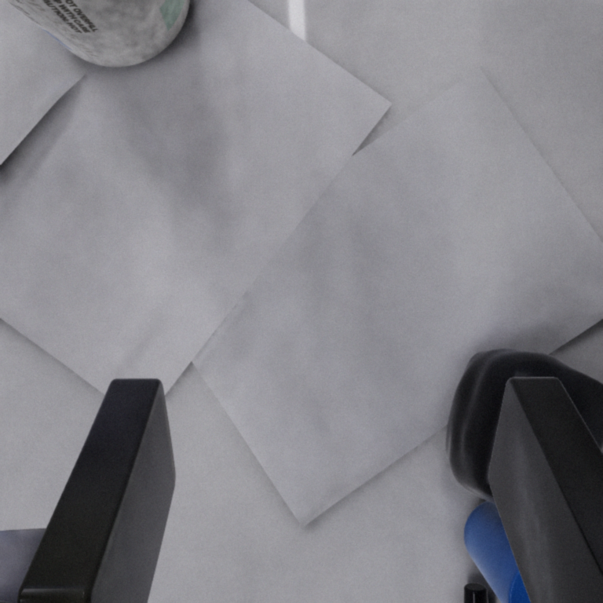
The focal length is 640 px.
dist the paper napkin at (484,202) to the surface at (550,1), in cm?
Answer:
~8.8 centimetres
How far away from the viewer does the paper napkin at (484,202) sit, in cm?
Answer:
~26.1 centimetres
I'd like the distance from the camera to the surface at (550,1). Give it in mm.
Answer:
~264 millimetres
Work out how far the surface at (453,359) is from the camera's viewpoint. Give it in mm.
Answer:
~260 millimetres
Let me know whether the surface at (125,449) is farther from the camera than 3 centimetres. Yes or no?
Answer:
Yes
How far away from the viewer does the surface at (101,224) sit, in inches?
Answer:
~10.3 inches
